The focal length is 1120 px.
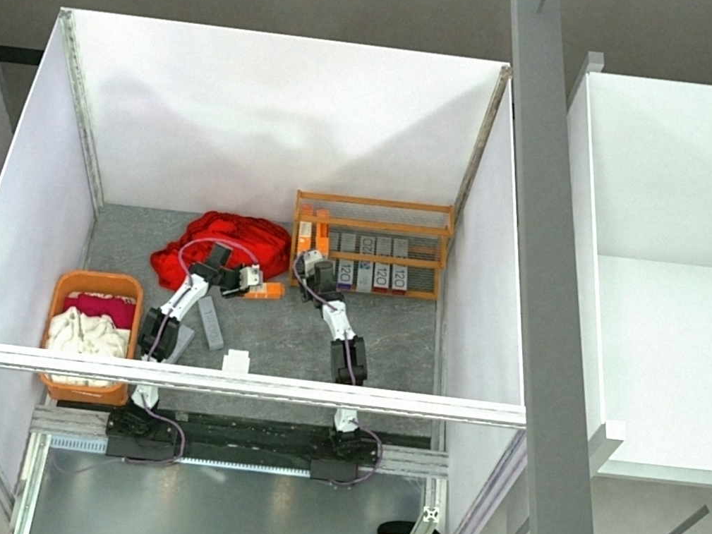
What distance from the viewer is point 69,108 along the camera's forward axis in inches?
125.15

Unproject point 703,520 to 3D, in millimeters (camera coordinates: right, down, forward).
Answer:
(1280, 936, 4203)

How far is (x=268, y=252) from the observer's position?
3593mm

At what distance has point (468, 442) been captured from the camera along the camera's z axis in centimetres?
310.2

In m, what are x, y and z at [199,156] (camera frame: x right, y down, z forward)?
(-0.485, -0.343, 3.462)

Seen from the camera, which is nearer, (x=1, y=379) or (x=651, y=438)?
(x=1, y=379)

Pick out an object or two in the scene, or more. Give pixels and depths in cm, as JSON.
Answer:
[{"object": "gray box", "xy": [212, 324], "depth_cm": 350.1}]

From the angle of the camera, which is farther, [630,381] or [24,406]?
[630,381]

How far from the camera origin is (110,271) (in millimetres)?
3595

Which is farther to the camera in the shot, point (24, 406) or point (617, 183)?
point (617, 183)

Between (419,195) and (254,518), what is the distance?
1117 millimetres

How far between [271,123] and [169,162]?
41.2 cm

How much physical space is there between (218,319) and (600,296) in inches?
49.44

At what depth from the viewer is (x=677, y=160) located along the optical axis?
3.310 m

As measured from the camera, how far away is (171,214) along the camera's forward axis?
3720 mm

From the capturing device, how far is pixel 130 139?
341.2cm

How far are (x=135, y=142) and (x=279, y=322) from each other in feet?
2.366

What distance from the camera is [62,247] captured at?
3391 millimetres
